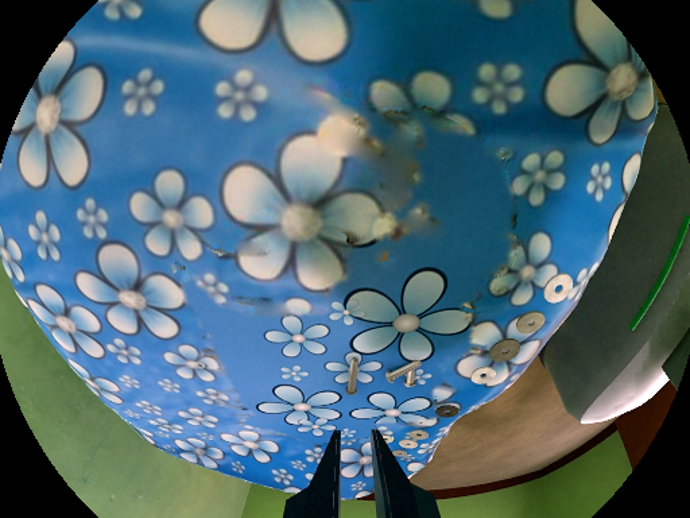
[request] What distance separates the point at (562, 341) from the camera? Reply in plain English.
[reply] It's 265mm away.
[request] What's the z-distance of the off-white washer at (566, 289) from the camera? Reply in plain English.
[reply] The off-white washer at (566, 289) sits about 86mm away.
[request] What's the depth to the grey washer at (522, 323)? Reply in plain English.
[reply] 104mm.
